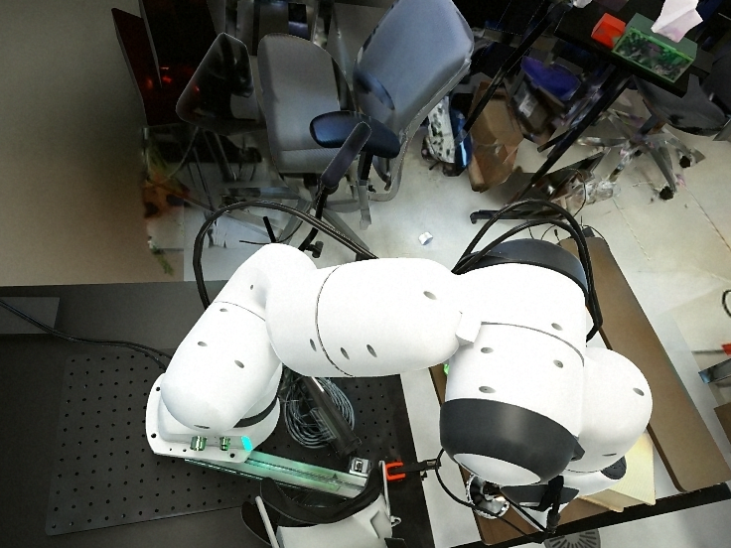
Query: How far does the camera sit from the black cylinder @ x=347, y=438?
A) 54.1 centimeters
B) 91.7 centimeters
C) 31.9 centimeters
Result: B
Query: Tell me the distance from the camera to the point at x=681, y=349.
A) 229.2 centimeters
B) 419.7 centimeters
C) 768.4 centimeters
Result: A
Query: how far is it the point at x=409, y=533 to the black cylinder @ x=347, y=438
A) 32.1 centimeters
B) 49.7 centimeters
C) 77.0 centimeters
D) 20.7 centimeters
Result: D
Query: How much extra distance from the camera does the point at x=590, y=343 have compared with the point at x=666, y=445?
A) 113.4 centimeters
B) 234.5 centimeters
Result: A
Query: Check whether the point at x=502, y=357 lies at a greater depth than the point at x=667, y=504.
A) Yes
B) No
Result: B
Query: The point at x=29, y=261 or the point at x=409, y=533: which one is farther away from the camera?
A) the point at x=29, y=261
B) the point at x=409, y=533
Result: A
